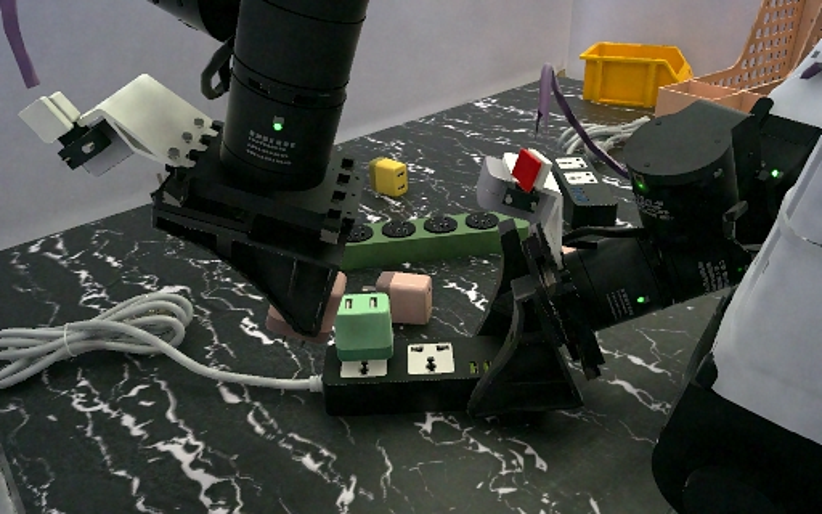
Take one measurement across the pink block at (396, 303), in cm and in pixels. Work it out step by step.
Physical size ≈ 4.4 cm
Opposite edges: (395, 322), (399, 273)
Apparent size = √((399 − 395)² + (322 − 273)²) = 49 px
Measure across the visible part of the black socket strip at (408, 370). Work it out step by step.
Physical size ≈ 5.6 cm
Opposite edges: (407, 339), (411, 412)
Apparent size = √((411 − 407)² + (412 − 339)²) = 73 px
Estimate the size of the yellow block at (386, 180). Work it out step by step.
Physical size ≈ 4.7 cm
Opposite edges: (386, 157), (386, 194)
Apparent size = 194 − 157 = 37 px
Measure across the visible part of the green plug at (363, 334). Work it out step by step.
Physical size ≈ 5.0 cm
Opposite edges: (363, 294), (363, 361)
Apparent size = 361 − 294 = 67 px
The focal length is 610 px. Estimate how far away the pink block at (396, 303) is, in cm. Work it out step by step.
Depth = focal length × physical size ÷ apparent size = 610 × 4.4 ÷ 49 = 54.8 cm
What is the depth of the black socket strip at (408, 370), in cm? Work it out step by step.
Depth = focal length × physical size ÷ apparent size = 610 × 5.6 ÷ 73 = 46.8 cm
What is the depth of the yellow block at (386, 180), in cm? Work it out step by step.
Depth = focal length × physical size ÷ apparent size = 610 × 4.7 ÷ 37 = 77.5 cm
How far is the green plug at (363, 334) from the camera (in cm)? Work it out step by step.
Depth = focal length × physical size ÷ apparent size = 610 × 5.0 ÷ 67 = 45.5 cm
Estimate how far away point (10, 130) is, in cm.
69.6
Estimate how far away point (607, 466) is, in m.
0.399
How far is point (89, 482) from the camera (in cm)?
40.8
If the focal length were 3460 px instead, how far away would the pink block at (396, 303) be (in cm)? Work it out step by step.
Depth = focal length × physical size ÷ apparent size = 3460 × 4.4 ÷ 49 = 310.7 cm
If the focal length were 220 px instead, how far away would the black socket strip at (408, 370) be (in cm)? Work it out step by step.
Depth = focal length × physical size ÷ apparent size = 220 × 5.6 ÷ 73 = 16.9 cm
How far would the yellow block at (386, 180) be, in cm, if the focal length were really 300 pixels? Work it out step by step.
Depth = focal length × physical size ÷ apparent size = 300 × 4.7 ÷ 37 = 38.1 cm
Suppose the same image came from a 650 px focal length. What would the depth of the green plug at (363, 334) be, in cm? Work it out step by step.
Depth = focal length × physical size ÷ apparent size = 650 × 5.0 ÷ 67 = 48.5 cm
